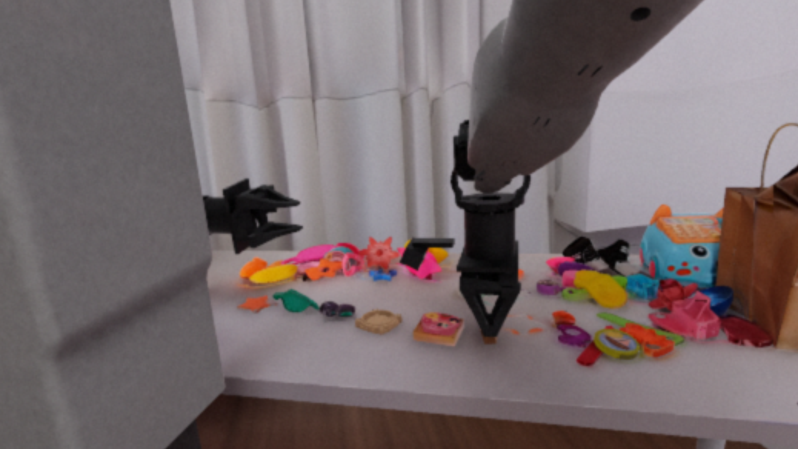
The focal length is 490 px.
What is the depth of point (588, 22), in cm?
28.1
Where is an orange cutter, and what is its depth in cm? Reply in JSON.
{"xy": [631, 328], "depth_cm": 59.9}
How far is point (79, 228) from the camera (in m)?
0.280
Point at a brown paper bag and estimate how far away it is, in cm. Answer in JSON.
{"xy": [734, 277], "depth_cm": 63.3}
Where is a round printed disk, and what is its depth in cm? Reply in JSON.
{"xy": [605, 339], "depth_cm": 56.9}
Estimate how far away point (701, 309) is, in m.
0.580
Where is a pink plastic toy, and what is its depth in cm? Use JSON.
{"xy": [700, 314], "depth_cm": 57.8}
